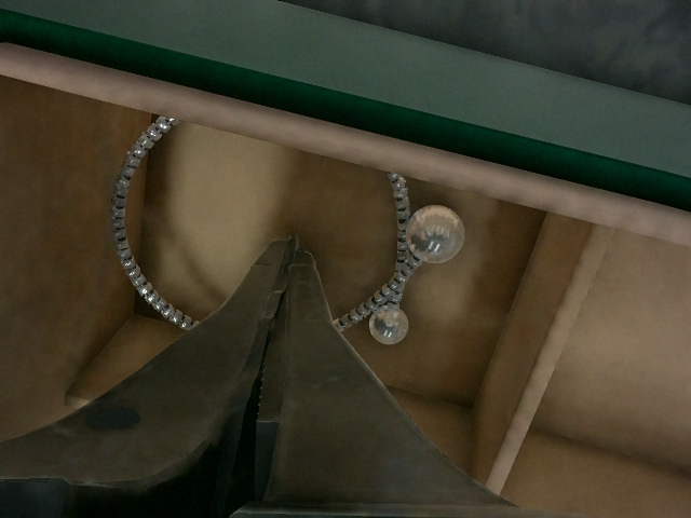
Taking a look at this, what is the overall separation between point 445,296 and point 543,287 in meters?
0.028

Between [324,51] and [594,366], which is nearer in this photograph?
[324,51]

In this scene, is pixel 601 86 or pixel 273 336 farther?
pixel 601 86

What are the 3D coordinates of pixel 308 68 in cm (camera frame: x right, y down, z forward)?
(-0.5, -2.4, 9.0)

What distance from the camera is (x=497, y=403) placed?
5.39 inches

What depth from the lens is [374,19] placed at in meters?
0.135

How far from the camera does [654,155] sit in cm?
8.7

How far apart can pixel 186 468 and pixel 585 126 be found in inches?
2.58

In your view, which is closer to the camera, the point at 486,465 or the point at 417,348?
the point at 486,465

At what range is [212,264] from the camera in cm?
15.5

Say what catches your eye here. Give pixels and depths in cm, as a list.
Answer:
- silver bracelet [431, 235]: 13.4 cm

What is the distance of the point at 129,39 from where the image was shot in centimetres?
8.4

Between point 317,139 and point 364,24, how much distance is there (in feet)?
0.203

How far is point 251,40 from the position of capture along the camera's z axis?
98 millimetres

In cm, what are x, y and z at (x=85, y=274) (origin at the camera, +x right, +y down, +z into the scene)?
(-4.7, 0.3, 13.1)

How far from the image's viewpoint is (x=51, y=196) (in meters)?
0.110

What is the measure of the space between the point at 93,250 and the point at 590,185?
0.088 metres

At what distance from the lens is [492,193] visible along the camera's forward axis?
0.254 ft
